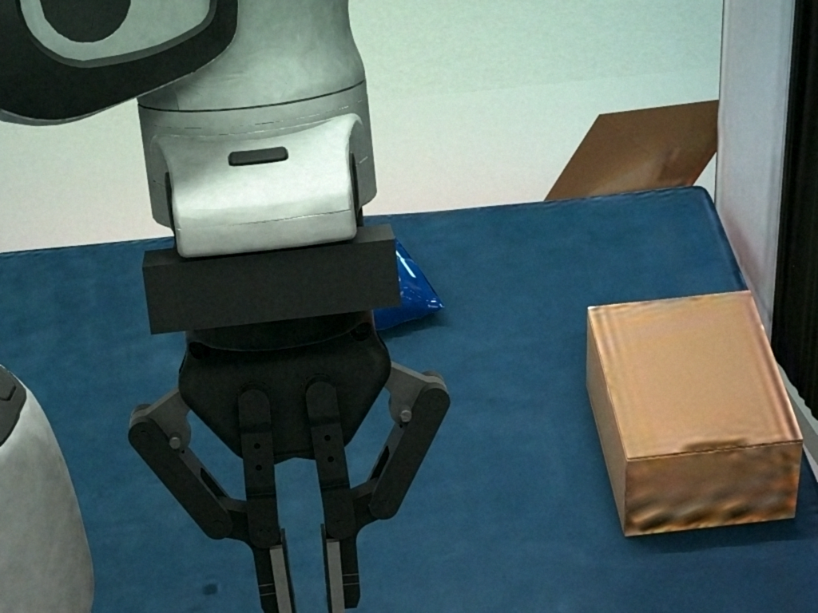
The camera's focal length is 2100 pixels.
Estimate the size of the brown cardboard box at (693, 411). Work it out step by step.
Actual span ≈ 12.5 cm
Edges: (681, 297), (707, 527)
Span in pixels = √((707 - 681)² + (527 - 297)²) = 231 px
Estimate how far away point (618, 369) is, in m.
1.07
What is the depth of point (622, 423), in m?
1.04
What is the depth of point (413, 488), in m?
1.09
